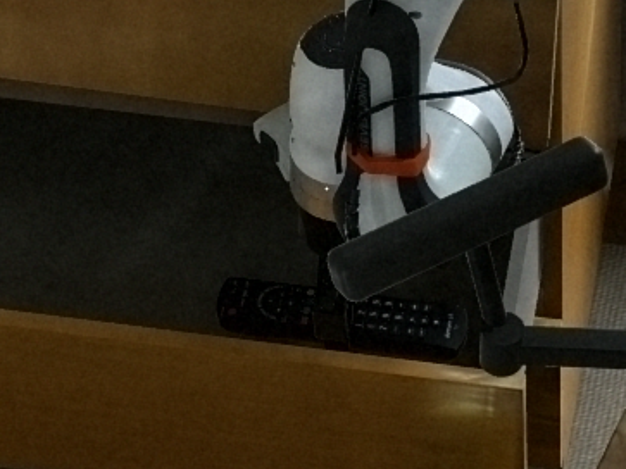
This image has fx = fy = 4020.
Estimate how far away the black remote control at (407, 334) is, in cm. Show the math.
Actual size ≈ 5.1 cm
Opposite edges: (405, 356), (412, 300)
Size in pixels = √((412 − 405)² + (356 − 300)²) = 56 px
Depth = focal length × actual size / size in pixels = 4020 × 5.1 / 56 = 366.1 cm
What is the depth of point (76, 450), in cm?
346.4
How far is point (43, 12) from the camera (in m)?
3.403
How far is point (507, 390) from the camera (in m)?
3.279
